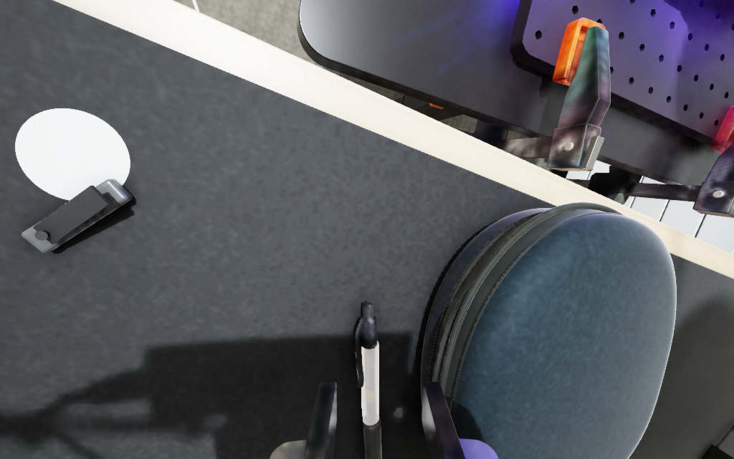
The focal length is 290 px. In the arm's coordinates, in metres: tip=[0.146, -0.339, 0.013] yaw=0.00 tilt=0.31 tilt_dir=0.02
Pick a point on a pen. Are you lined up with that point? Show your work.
Pen: pixel (368, 364)
Spot straight below the gripper: (356, 347)
Offset right in the image ≈ 0.007 m
Offset up in the image ≈ -0.014 m
Image right, in the arm's axes = (cos(yaw), sin(yaw)) = (cos(0.00), sin(0.00)) = (1.000, 0.000)
Image up, in the arm's axes = (-sin(yaw), cos(yaw)) = (0.000, 1.000)
Move = offset right × image right + offset up × image up = 0.007 × (1.000, 0.000) + (-0.014) × (0.000, 1.000) = (0.007, -0.014) m
Target = tip + move = (0.146, -0.339) + (0.007, -0.014) = (0.153, -0.353) m
Length of the move = √(0.007² + (-0.014)²) = 0.016 m
Lined up (within 0.02 m)? 0.016 < 0.02, so yes
